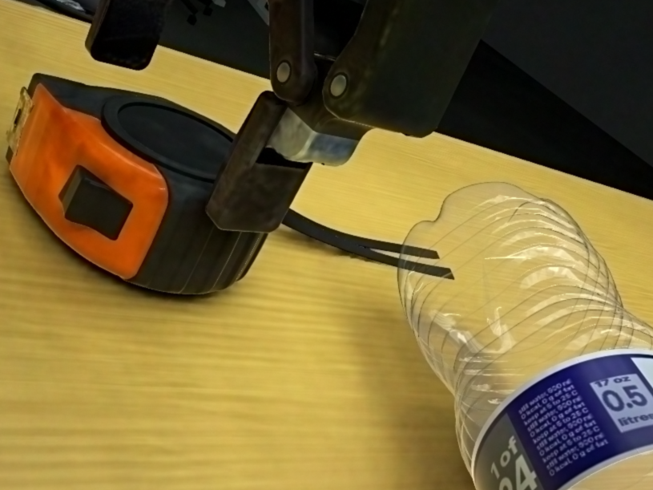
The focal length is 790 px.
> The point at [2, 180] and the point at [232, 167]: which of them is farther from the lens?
The point at [2, 180]
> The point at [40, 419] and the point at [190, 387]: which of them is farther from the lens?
The point at [190, 387]
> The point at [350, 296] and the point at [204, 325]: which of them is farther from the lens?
The point at [350, 296]
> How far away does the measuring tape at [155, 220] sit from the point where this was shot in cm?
Roughly 21.3 centimetres
